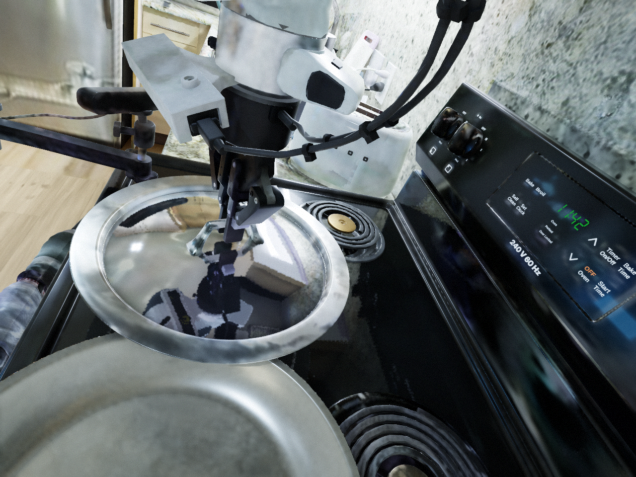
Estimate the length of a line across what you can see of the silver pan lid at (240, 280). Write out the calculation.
Real size: about 29.7 cm
Endpoints: (74, 233), (342, 310)
Size in pixels = sqrt((342 - 74)^2 + (310 - 233)^2) = 279 px
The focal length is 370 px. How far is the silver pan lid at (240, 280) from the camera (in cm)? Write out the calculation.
Depth = focal length * real size / size in pixels = 370 * 29.7 / 279 = 39.4 cm
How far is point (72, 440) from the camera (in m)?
0.306
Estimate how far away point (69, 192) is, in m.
1.922
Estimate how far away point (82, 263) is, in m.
0.361
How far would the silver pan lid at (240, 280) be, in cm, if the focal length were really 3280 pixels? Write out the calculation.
Depth = focal length * real size / size in pixels = 3280 * 29.7 / 279 = 349.2 cm
